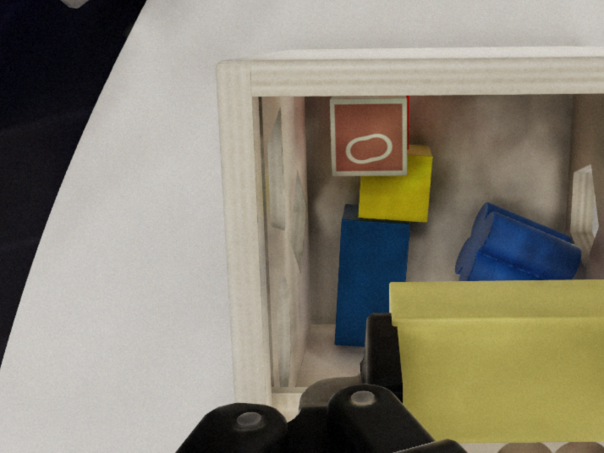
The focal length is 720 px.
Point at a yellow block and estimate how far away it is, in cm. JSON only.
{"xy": [452, 350], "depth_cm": 15.5}
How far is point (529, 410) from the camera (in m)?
0.158
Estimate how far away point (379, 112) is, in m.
0.266
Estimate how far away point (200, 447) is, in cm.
10.7
